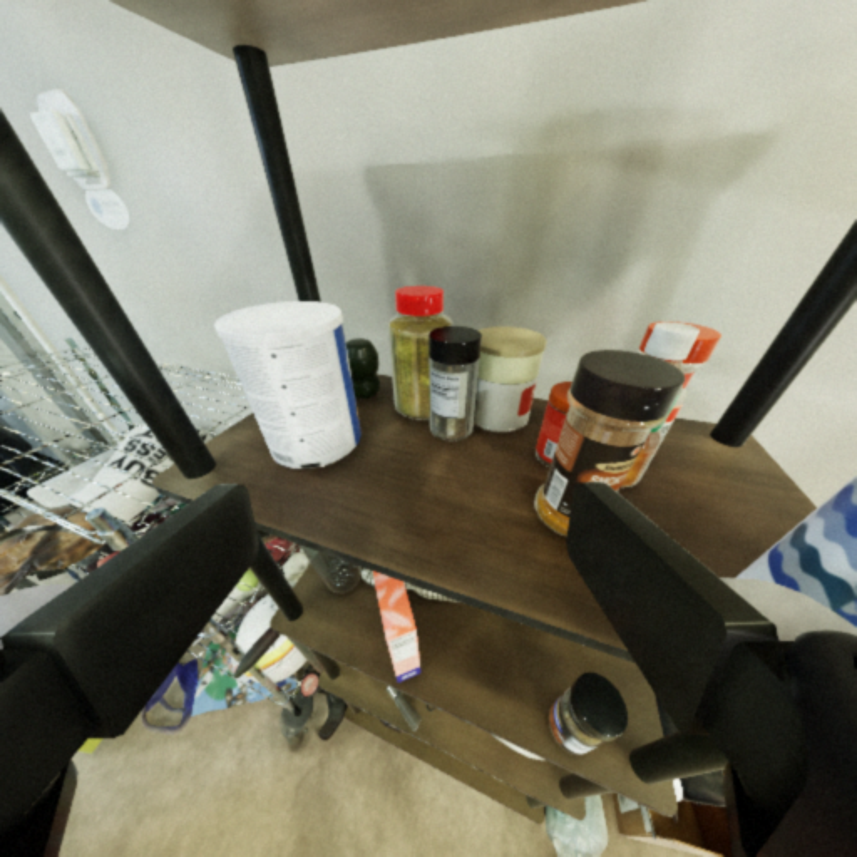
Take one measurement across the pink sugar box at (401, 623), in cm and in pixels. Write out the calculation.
Physical span ≈ 3.8 cm
Edges: (383, 627), (415, 621)
Span in the image = √((415 - 383)² + (627 - 621)²) = 33 px
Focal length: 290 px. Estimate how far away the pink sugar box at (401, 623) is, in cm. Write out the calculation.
Distance from the camera = focal length · physical span / span in the image = 290 · 3.8 / 33 = 33.4 cm
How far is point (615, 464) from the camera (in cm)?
18.7
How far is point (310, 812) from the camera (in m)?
0.79
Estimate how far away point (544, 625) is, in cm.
18.7
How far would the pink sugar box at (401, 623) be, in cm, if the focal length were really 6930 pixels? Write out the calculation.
Distance from the camera = focal length · physical span / span in the image = 6930 · 3.8 / 33 = 798.0 cm
